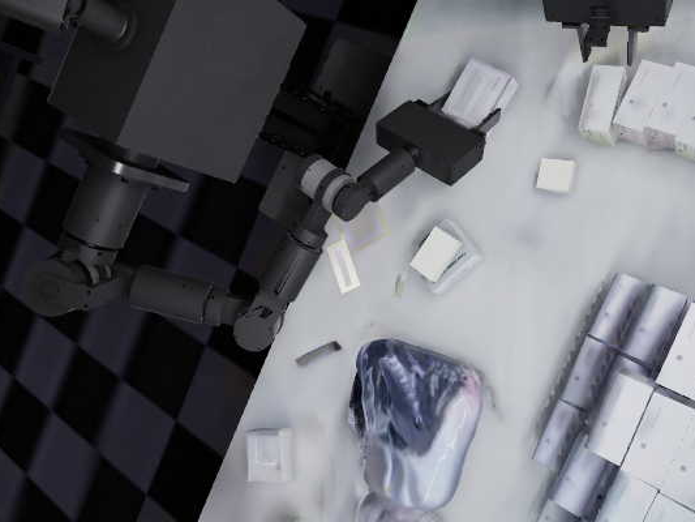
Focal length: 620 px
> How far away from the viewer does the stack box located at (616, 303) sit? Answer in a sentence.
The distance from the camera to the stack box located at (616, 303) comes out to 0.869m.
> What's the distance from my viewpoint to the point at (286, 88)? Answer in a sentence.
The distance from the camera to the point at (286, 88) comes out to 1.417m.
> Order the point at (471, 82) and the point at (309, 122) by distance to the camera: which is closest? Use a full sentence.
Comparing the point at (471, 82) and the point at (309, 122), the smaller distance from the camera belongs to the point at (471, 82).
> The point at (471, 82) to the stack box located at (616, 303), how far? Use a full sentence.
The point at (471, 82) and the stack box located at (616, 303) sit about 0.430m from each other.
